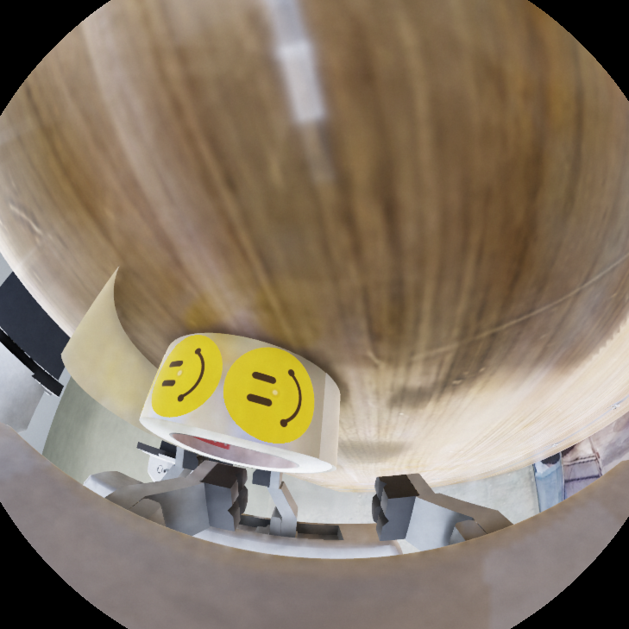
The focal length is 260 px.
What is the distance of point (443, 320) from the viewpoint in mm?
56

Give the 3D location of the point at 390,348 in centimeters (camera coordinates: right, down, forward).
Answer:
(2.0, 0.9, 6.6)

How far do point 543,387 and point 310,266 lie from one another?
0.404 ft

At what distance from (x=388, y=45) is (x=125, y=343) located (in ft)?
0.347

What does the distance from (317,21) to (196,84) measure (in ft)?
0.063

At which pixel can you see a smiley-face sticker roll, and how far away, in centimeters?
[228, 411], 5.3 centimeters

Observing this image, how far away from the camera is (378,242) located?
0.043m

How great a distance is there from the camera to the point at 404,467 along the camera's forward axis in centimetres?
23.8

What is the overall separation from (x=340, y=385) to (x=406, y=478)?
39 mm

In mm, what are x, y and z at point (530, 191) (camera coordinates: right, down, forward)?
(37, -21, 29)

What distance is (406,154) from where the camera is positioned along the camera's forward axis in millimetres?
30

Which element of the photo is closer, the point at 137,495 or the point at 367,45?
the point at 367,45

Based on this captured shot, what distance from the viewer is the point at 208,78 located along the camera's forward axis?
0.023m

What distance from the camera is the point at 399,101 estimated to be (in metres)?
0.025

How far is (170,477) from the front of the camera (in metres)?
0.109

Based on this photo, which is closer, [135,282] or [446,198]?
[446,198]

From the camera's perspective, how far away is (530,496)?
564 millimetres

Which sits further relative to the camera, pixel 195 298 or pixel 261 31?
pixel 195 298
